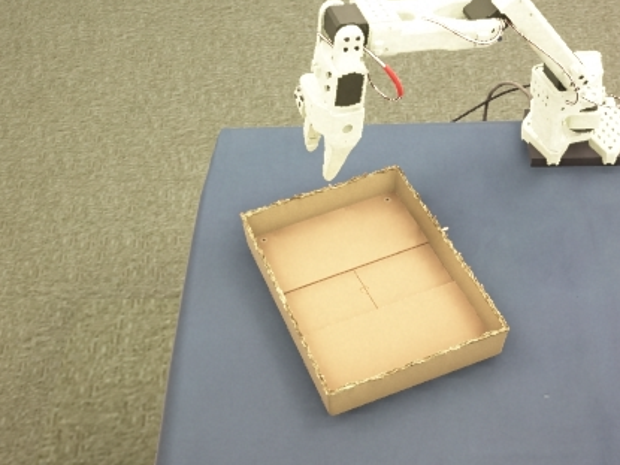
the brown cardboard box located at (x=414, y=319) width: 17 cm
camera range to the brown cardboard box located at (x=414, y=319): 91 cm
